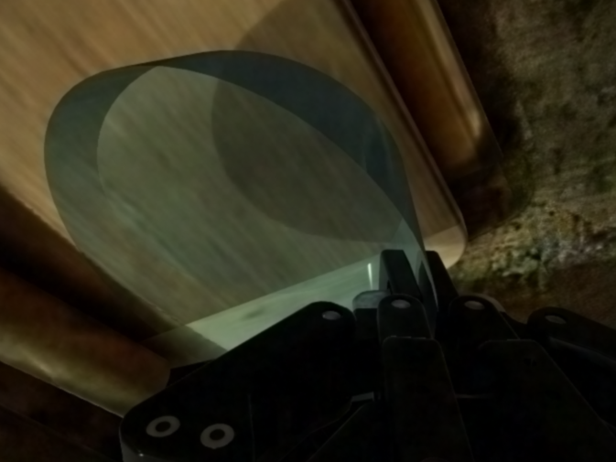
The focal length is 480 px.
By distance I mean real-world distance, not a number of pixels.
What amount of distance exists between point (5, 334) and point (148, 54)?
173 mm

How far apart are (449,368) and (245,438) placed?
0.216ft

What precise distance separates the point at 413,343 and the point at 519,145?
181 mm

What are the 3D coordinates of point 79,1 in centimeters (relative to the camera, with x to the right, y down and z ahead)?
(-8.2, -8.3, 17.4)

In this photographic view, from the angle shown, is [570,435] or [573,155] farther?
[573,155]

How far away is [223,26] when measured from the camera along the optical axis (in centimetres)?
17.6

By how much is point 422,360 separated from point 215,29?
0.469 ft

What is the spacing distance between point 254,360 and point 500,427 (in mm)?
48

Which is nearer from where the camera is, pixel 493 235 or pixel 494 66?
pixel 494 66

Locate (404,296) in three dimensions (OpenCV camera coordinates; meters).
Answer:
(0.025, 0.017, 0.124)

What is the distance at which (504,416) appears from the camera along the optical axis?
0.286 feet

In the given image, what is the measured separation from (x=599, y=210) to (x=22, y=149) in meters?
0.298

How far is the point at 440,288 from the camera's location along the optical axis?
0.443 feet

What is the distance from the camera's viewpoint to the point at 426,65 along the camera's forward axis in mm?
200

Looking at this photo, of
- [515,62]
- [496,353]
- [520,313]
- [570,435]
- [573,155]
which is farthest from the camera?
[520,313]

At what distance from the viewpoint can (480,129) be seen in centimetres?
21.9

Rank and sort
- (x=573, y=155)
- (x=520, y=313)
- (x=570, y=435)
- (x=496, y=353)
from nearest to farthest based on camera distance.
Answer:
(x=570, y=435), (x=496, y=353), (x=573, y=155), (x=520, y=313)

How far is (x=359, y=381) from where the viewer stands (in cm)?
11.8

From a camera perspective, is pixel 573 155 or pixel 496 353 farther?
pixel 573 155

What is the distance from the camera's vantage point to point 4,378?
1.085ft

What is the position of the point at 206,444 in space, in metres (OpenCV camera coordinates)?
(-0.016, 0.034, 0.078)

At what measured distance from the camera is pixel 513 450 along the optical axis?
0.079 meters

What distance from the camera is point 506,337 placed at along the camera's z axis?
0.107m
